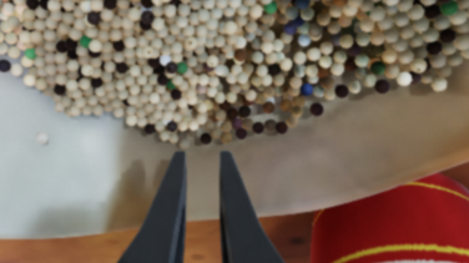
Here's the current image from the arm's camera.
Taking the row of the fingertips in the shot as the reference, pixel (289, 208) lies below it.
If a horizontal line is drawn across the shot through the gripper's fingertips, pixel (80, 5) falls above it.
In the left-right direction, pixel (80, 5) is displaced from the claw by 50mm to the left.
